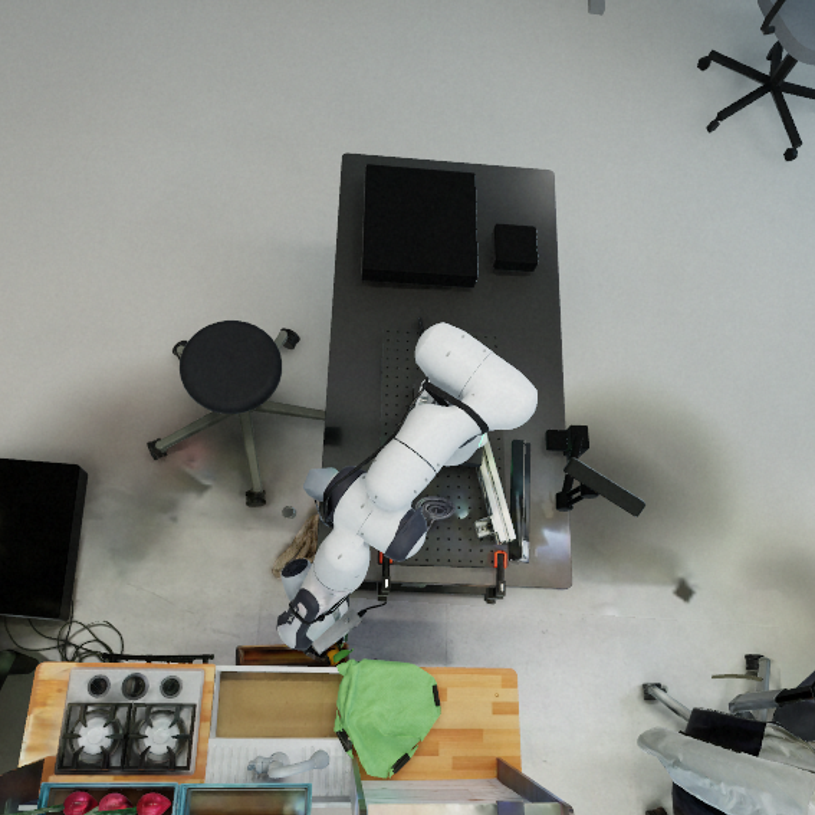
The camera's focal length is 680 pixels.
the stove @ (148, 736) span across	29 cm.
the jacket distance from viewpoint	138 cm.
